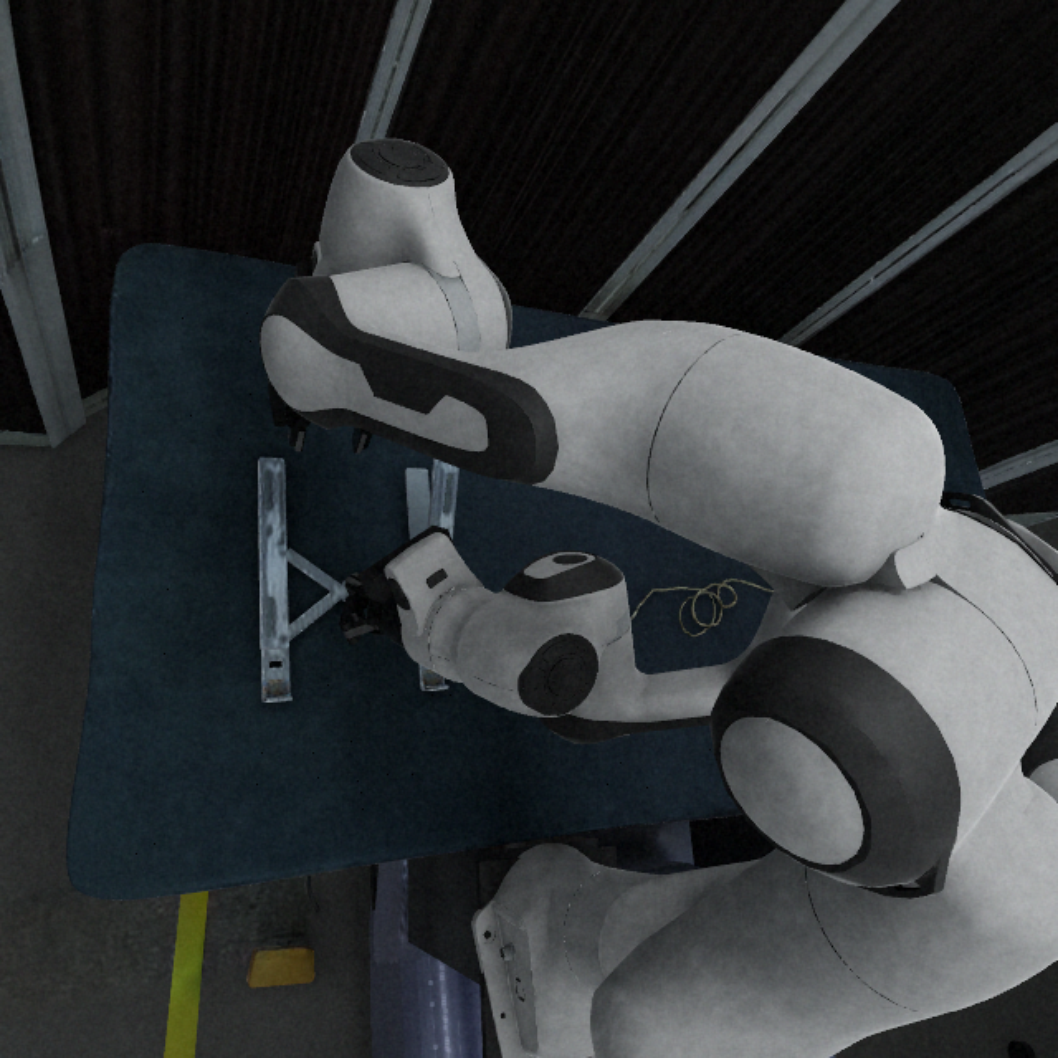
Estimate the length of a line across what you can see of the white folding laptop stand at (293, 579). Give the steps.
True span ≈ 7.9 cm
Endpoints: (259, 580), (333, 579)
Span in the image = √((333 - 259)² + (580 - 579)²) = 74 px
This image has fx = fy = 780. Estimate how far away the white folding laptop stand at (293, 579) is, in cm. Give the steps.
Depth = focal length · true span / span in the image = 780 · 7.9 / 74 = 83.3 cm
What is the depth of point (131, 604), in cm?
78.7
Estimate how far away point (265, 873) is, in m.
0.764
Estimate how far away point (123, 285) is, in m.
0.881
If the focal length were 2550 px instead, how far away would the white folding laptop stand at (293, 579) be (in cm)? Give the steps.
Depth = focal length · true span / span in the image = 2550 · 7.9 / 74 = 272.2 cm
